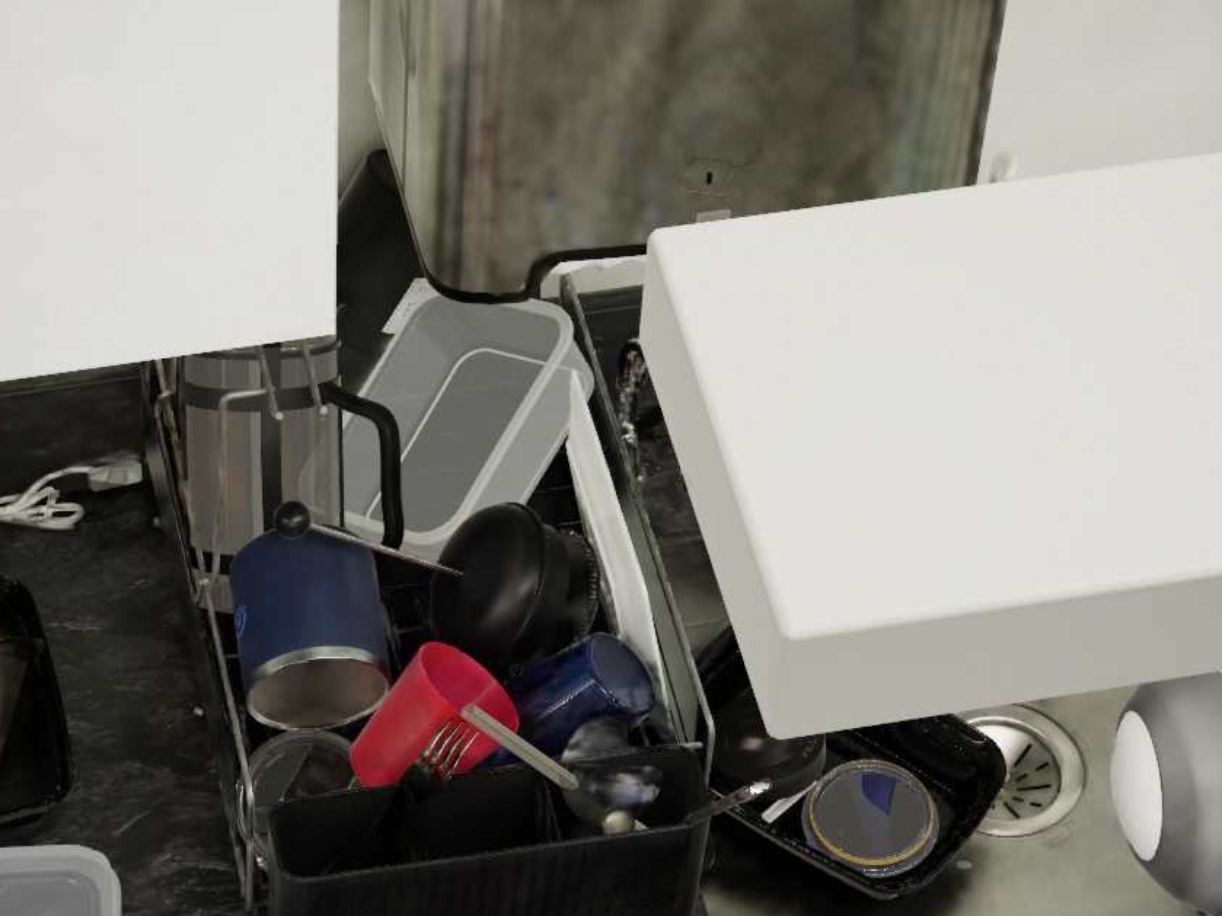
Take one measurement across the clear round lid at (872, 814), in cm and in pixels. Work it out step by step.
Physical size ≈ 8.9 cm
Edge pixels: (814, 786), (933, 845)
Apparent size = √((933 − 814)² + (845 − 786)²) = 133 px
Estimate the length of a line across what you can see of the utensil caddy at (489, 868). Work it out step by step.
Physical size ≈ 26.3 cm
Edge pixels: (268, 901), (707, 836)
Apparent size = √((707 − 268)² + (901 − 836)²) = 444 px
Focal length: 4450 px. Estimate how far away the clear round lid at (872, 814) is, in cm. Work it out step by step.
Depth = focal length × physical size ÷ apparent size = 4450 × 8.9 ÷ 133 = 297.8 cm
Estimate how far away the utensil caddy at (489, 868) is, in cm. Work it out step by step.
Depth = focal length × physical size ÷ apparent size = 4450 × 26.3 ÷ 444 = 263.6 cm
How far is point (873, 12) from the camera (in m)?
2.534
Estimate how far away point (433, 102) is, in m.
2.560
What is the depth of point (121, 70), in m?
2.272
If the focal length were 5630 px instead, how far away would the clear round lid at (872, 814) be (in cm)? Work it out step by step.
Depth = focal length × physical size ÷ apparent size = 5630 × 8.9 ÷ 133 = 376.7 cm
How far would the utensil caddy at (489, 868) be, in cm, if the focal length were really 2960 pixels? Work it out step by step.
Depth = focal length × physical size ÷ apparent size = 2960 × 26.3 ÷ 444 = 175.3 cm
